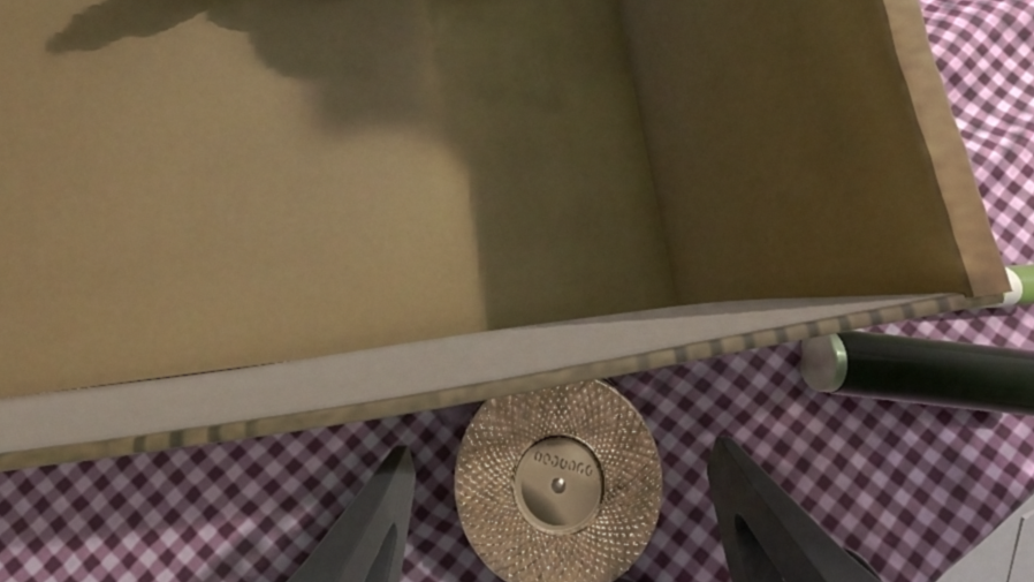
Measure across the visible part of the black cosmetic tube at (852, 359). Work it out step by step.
Physical span: about 2.1 cm
Edges: (849, 395), (856, 330)
Apparent span = sqrt((856 - 849)^2 + (395 - 330)^2) = 65 px
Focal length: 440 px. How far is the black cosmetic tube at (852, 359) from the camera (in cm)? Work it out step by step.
Depth = focal length * physical span / apparent span = 440 * 2.1 / 65 = 14.2 cm
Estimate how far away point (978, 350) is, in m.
0.140
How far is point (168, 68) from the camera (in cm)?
17.5
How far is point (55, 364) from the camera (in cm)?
15.3
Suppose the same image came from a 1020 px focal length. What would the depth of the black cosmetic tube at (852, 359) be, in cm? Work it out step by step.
Depth = focal length * physical span / apparent span = 1020 * 2.1 / 65 = 33.0 cm
